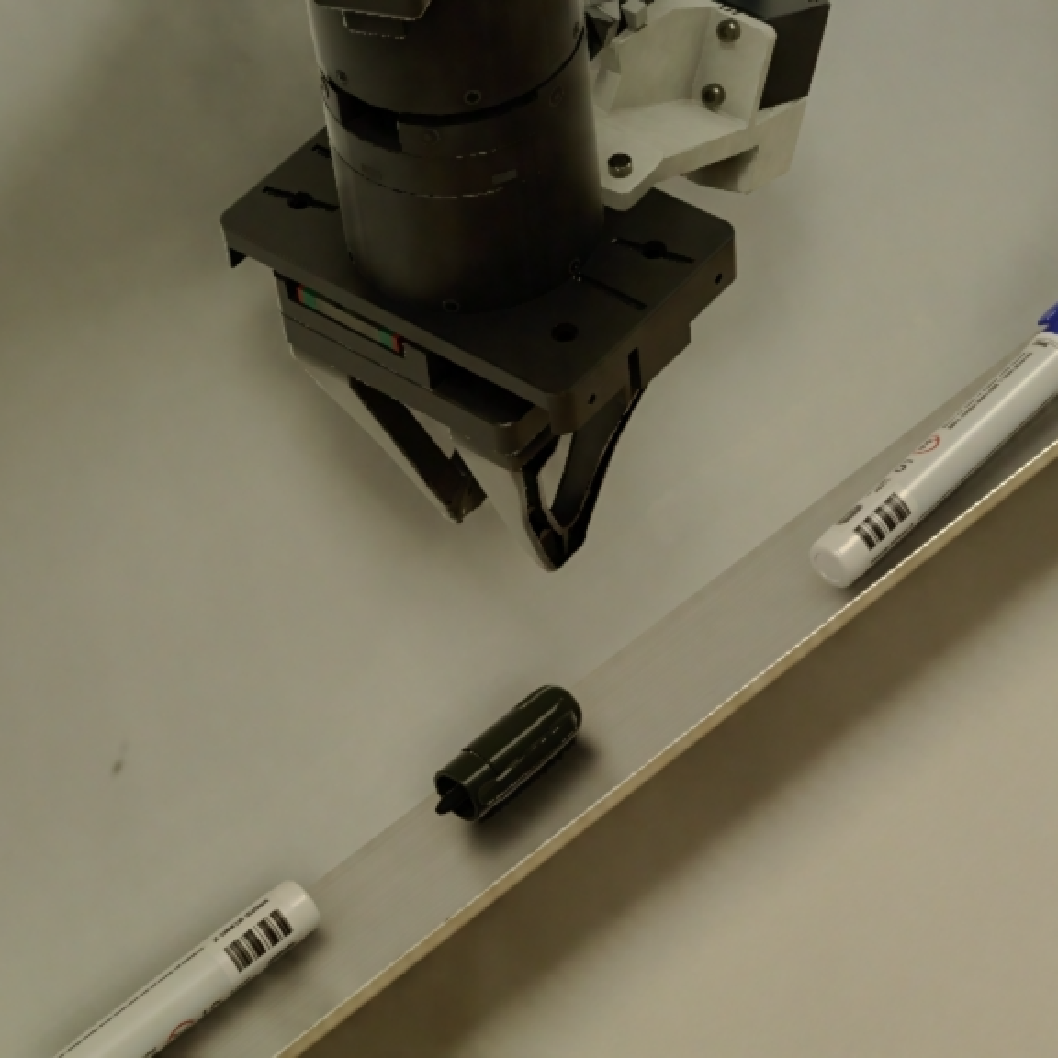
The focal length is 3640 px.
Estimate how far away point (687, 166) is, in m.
0.818
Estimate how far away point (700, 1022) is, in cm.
101.4
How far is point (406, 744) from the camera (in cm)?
91.6
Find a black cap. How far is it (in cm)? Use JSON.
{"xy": [474, 765], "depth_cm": 90.5}
